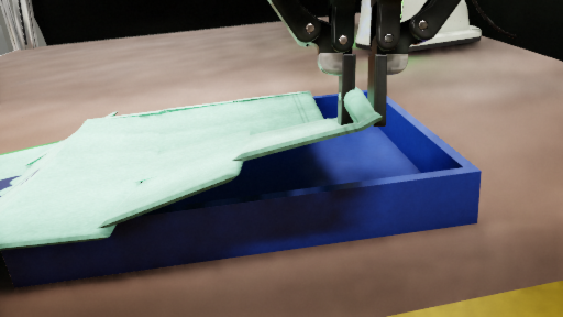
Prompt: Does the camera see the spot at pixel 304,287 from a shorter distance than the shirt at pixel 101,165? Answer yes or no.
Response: Yes

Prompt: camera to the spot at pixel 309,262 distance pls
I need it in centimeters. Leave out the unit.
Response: 29.6

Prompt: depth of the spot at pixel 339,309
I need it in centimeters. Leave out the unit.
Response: 25.4

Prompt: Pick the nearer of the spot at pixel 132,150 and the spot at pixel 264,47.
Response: spot at pixel 132,150

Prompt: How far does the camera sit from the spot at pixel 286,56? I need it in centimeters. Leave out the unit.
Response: 94.6

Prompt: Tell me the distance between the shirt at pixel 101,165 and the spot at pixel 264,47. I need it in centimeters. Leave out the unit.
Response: 75.5

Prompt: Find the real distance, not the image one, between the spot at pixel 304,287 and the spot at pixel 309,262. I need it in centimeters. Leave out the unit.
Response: 2.5

